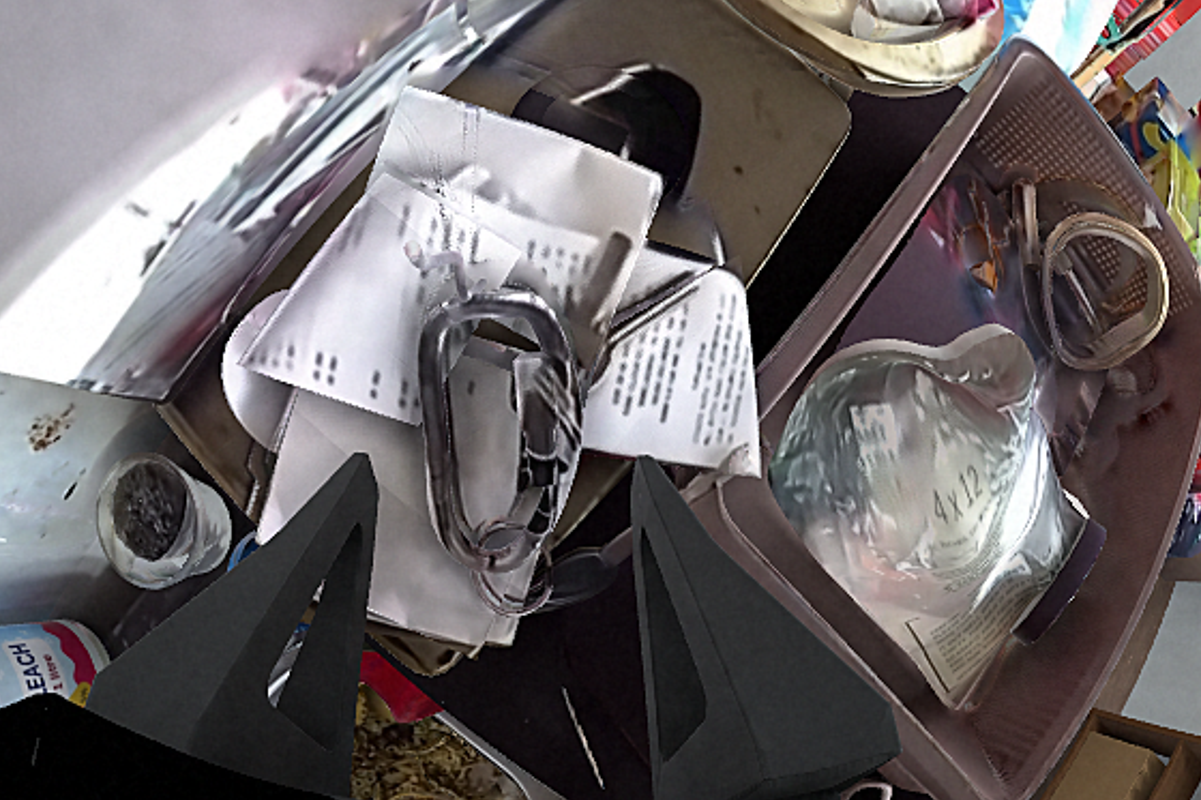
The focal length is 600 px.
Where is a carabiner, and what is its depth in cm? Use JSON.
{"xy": [539, 389], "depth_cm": 14.3}
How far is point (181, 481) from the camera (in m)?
0.35
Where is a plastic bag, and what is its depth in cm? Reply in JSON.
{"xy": [951, 423], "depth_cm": 18.2}
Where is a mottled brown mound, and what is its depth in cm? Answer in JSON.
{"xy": [472, 786], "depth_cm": 60.6}
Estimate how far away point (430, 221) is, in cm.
15.2
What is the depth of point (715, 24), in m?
0.21
